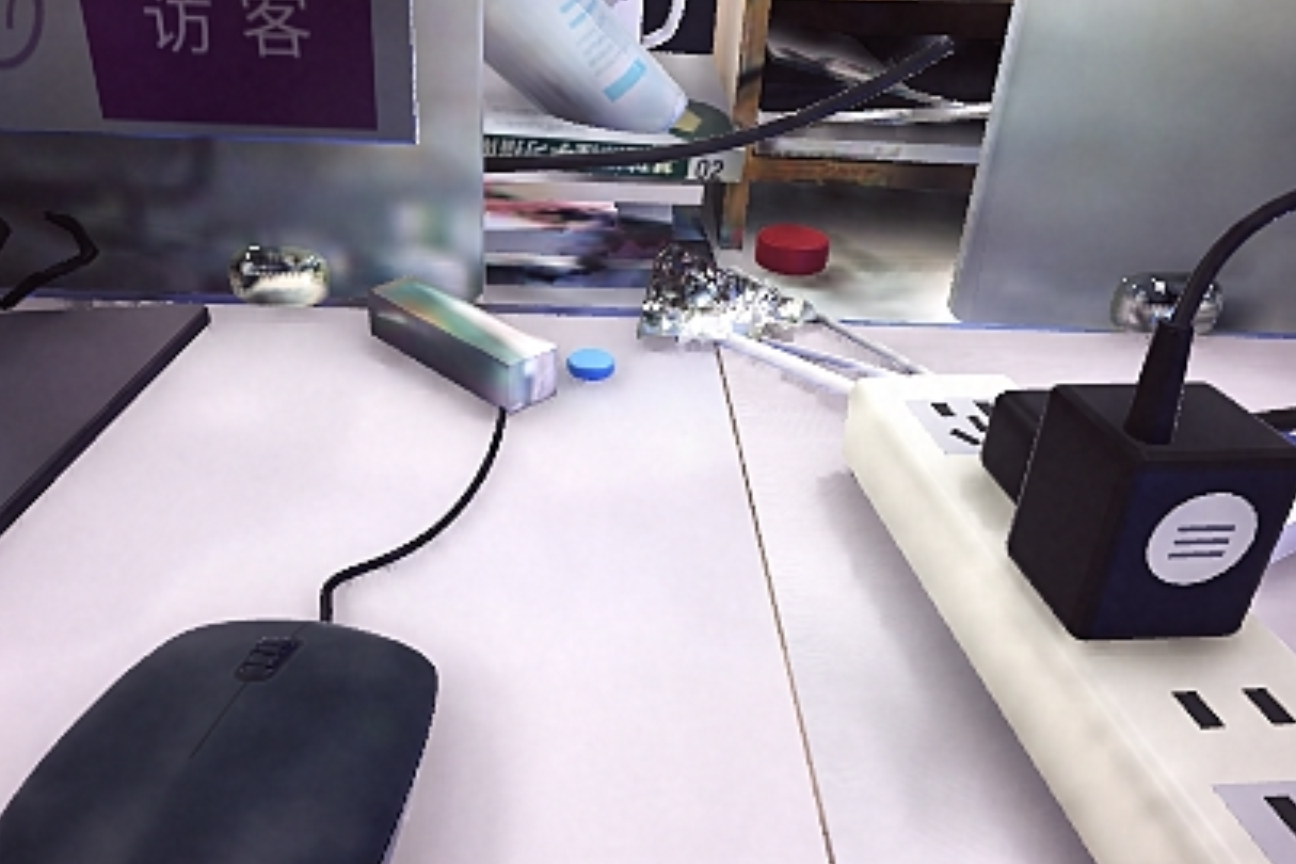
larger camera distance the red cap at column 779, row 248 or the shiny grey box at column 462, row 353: the red cap
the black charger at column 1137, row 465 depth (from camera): 18 cm
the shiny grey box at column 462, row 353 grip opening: 3 cm
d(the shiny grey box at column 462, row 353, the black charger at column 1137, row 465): 22 cm
